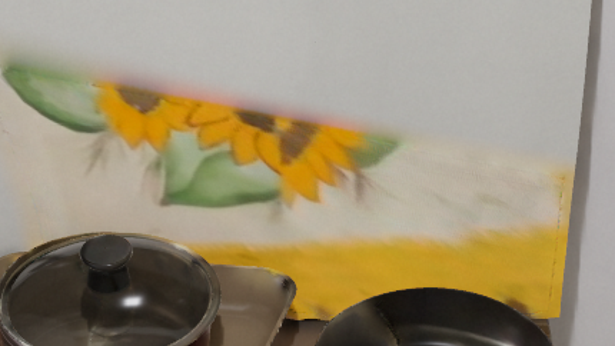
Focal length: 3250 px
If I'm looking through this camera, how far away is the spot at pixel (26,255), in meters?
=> 2.6 meters.
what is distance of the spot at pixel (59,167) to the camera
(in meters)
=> 2.6 meters.
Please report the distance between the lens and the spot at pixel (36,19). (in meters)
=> 2.6 meters.
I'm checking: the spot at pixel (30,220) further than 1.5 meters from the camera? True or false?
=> True.
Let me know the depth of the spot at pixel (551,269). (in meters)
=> 2.7 meters.
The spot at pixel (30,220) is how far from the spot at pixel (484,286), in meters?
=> 0.4 meters.
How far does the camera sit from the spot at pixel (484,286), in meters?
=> 2.7 meters.
